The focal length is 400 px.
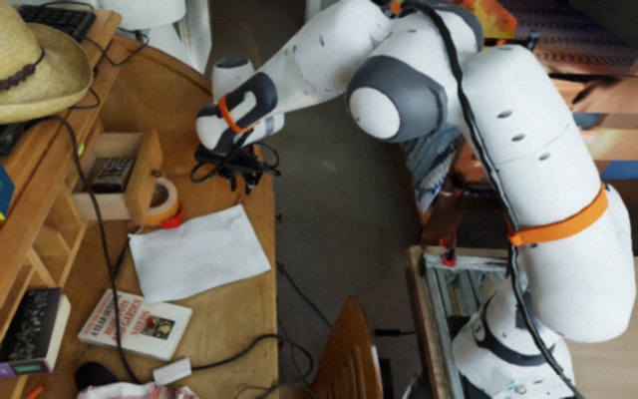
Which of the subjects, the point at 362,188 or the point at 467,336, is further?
the point at 362,188

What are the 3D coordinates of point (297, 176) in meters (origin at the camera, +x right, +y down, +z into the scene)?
(-0.120, -0.131, 2.261)

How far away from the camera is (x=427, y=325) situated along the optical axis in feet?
2.836

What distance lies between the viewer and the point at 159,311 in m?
0.813

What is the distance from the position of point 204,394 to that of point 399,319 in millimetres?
1104

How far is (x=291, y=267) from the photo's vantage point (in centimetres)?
181.9

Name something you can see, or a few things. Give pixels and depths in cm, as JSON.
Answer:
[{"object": "white paperback book", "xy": [141, 333], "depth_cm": 77.8}, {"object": "white paper", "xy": [235, 253], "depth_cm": 95.0}]

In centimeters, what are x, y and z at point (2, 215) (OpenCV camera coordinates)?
(-34.3, 1.8, 43.8)

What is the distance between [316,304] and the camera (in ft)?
5.567

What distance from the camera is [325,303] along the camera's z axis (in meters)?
1.704

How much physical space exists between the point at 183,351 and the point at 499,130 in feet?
2.227

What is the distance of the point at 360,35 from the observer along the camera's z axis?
49.7 centimetres

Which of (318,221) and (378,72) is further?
(318,221)

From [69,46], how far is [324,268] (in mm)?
1361

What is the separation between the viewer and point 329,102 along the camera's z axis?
9.320ft

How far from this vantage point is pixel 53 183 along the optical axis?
560 mm

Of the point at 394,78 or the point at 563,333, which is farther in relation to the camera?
the point at 563,333

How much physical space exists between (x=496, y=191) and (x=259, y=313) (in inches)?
22.33
